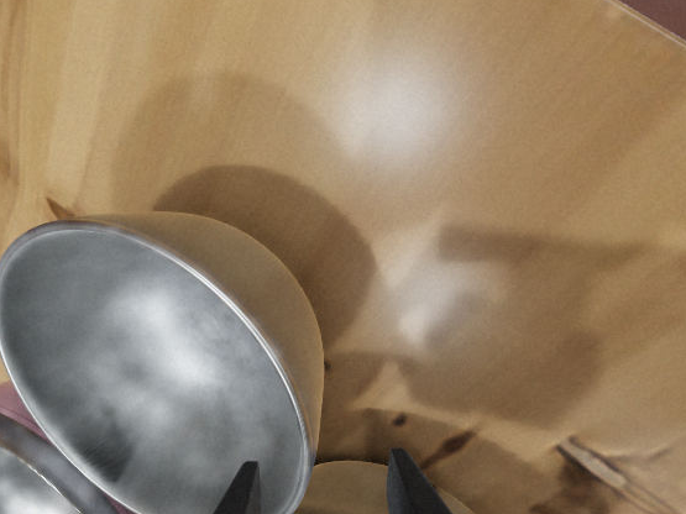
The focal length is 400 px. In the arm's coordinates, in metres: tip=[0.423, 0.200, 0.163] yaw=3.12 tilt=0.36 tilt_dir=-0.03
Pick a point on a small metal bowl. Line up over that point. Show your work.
Small metal bowl: at (158, 315)
Going straight down, the gripper lands at: (382, 322)
Offset right in the image ≈ -0.089 m
Offset up in the image ≈ -0.007 m
Image right, in the arm's axes = (cos(yaw), sin(yaw)) = (cos(3.12), sin(3.12)) = (-1.000, 0.022)
Image up, in the arm's axes = (-sin(yaw), cos(yaw)) = (-0.022, -1.000)
Move = offset right * image right + offset up * image up = -0.089 * (-1.000, 0.022) + (-0.007) * (-0.022, -1.000) = (0.089, 0.005) m
New position = tip + move = (0.423, 0.200) + (0.089, 0.005) = (0.512, 0.205) m
Length of the move = sqrt(0.089^2 + 0.005^2) = 0.089 m
Lined up already (within 0.02 m)? 0.089 >= 0.02, so no
